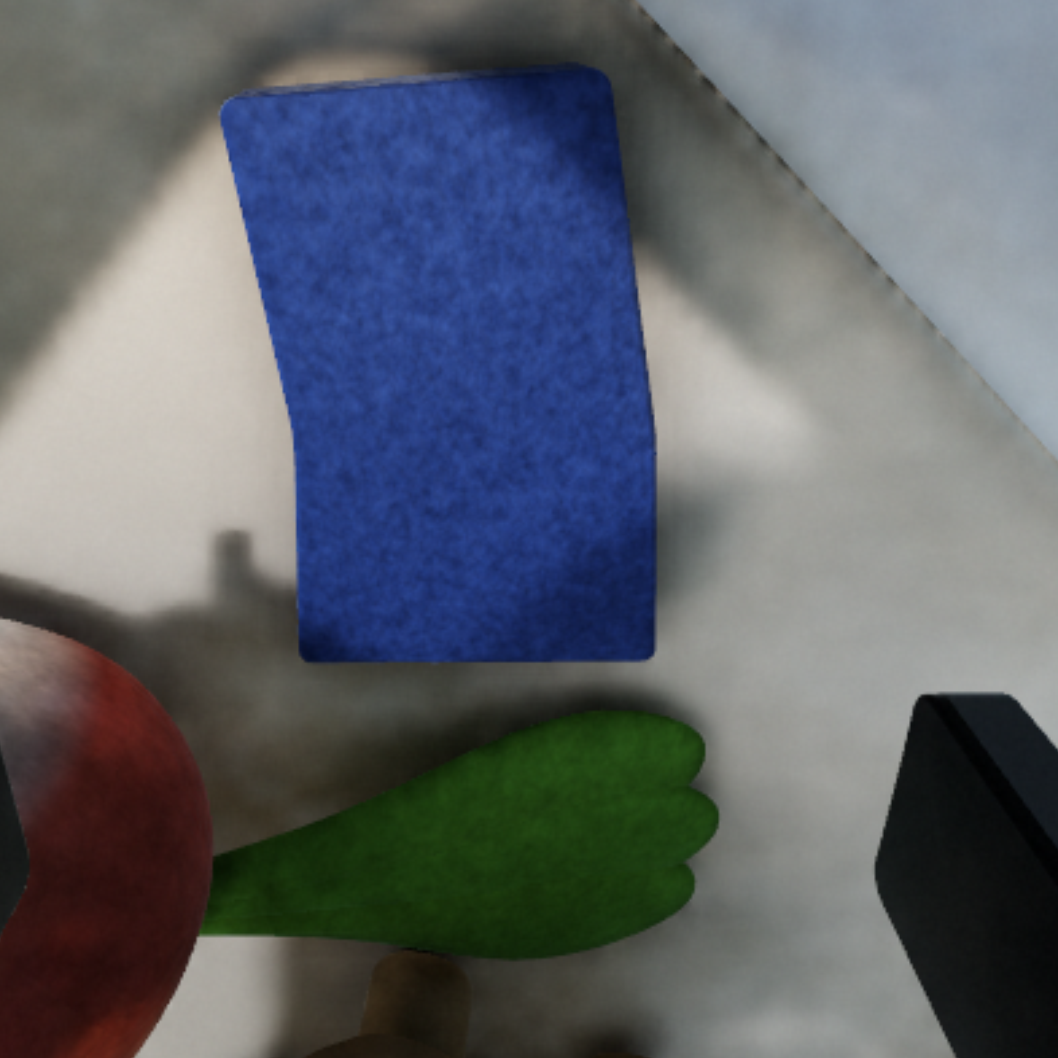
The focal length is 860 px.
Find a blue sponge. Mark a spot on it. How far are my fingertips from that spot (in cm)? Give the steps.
Where the fingertips would meet: pixel (446, 711), depth ≈ 8.0 cm
Blue sponge: pixel (518, 259), depth ≈ 11.8 cm
Ahead = object depth − fingertip depth = 11.8 − 8.0 = 3.8 cm
Right of the fingertips ≈ 0.9 cm
Down from the fingertips ≈ -4.8 cm
Straight-line distance = √(ahead² + right² + down²) = √(3.8² + 0.9² + (-4.8)²) = 6.2 cm
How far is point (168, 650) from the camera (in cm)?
16.0
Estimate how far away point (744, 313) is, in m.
0.141
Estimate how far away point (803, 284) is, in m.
0.139
